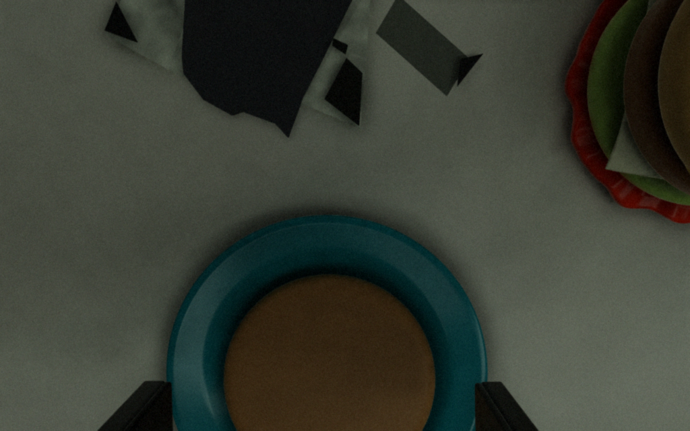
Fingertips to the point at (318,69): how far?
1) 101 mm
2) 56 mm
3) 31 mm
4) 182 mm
1
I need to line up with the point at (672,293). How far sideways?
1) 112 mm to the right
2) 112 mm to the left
1
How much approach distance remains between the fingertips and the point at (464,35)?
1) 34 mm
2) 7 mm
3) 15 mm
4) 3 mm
1
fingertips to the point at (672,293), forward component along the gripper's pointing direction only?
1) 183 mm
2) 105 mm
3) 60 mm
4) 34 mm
4
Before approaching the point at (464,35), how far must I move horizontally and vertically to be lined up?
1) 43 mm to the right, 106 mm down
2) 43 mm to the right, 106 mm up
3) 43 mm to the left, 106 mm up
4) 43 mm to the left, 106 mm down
2
